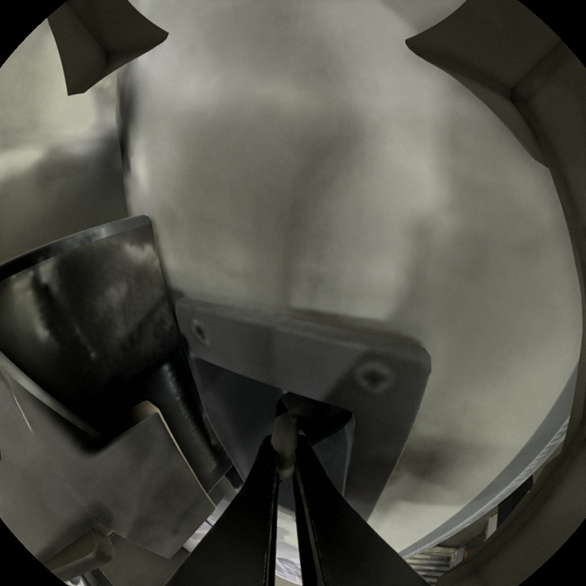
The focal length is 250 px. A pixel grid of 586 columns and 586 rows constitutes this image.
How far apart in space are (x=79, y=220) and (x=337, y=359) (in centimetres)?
7.5

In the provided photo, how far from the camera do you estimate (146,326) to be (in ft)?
0.209

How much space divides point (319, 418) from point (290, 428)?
0.051ft

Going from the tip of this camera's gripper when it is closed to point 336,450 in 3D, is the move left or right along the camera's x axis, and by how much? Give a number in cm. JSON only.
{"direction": "right", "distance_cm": 2.8}

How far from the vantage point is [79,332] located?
0.148 ft

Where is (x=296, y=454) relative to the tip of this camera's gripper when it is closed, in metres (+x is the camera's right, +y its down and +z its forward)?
(0.004, -0.006, -0.014)

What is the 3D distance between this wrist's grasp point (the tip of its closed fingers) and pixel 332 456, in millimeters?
54

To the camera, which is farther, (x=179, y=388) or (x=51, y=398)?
(x=179, y=388)

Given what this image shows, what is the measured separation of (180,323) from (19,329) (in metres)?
0.044

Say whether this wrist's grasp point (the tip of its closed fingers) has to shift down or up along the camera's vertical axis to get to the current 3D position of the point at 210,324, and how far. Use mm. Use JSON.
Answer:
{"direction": "up", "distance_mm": 52}

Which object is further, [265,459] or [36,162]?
[265,459]

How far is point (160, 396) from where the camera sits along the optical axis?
2.68 inches

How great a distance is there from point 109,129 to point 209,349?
0.079 metres

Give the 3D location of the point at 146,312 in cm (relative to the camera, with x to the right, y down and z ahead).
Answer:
(-4.1, 0.6, 6.4)

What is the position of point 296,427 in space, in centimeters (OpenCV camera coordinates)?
(0.1, 4.7, 8.0)

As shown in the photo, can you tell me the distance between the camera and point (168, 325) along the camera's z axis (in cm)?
7.1

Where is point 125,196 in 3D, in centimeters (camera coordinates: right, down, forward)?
(-5.3, -3.1, 6.4)

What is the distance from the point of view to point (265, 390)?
0.109m

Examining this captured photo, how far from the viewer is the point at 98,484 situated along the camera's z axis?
40mm

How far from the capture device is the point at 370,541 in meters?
0.033

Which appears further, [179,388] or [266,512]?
[179,388]

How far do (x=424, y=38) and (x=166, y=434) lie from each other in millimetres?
93

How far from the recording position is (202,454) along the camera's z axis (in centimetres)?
8.5

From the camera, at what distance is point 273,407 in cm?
11.7

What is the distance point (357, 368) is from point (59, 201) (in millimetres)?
83
